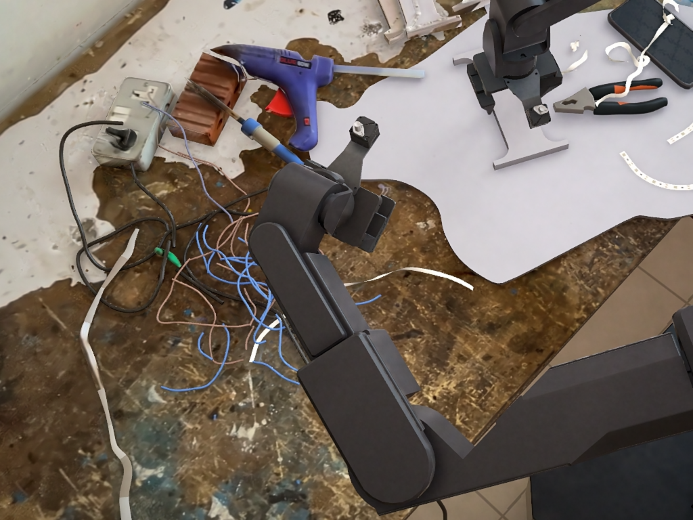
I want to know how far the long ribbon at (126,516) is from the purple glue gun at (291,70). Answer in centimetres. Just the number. 68
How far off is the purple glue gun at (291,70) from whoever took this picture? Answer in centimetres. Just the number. 143
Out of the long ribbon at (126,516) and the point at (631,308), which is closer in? long ribbon at (126,516)
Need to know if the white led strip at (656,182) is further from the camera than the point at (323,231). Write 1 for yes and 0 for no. 1
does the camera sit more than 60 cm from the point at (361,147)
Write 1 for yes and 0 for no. 1
